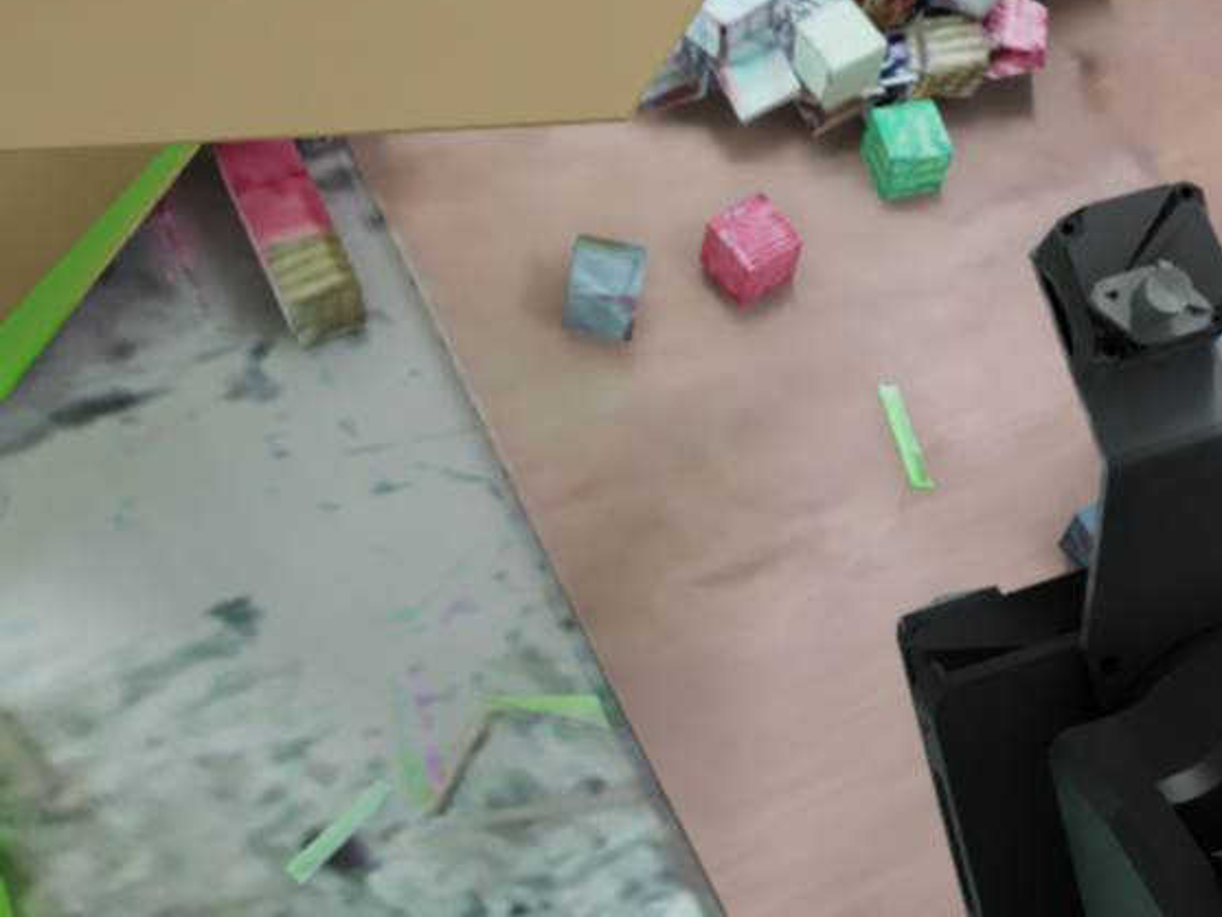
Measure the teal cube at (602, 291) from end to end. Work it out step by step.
Physical size ≈ 2.8 cm
Edge pixels: (594, 335), (613, 239)
Size in pixels = √((613 - 594)² + (335 - 239)²) = 98 px
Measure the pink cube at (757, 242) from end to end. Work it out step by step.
Physical size ≈ 2.7 cm
Edge pixels: (715, 278), (785, 219)
Size in pixels = √((785 - 715)² + (278 - 219)²) = 92 px
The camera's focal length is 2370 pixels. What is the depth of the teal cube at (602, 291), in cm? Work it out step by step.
Distance from the camera = focal length · physical size / size in pixels = 2370 · 2.8 / 98 = 67.7 cm
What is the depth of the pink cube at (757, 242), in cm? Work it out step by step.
Distance from the camera = focal length · physical size / size in pixels = 2370 · 2.7 / 92 = 69.6 cm
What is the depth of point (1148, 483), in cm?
39.5
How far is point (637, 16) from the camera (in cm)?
42.6
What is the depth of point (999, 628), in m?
0.42
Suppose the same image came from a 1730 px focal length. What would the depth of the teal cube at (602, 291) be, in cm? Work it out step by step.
Distance from the camera = focal length · physical size / size in pixels = 1730 · 2.8 / 98 = 49.4 cm
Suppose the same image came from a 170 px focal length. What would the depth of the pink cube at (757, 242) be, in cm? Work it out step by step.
Distance from the camera = focal length · physical size / size in pixels = 170 · 2.7 / 92 = 5.0 cm
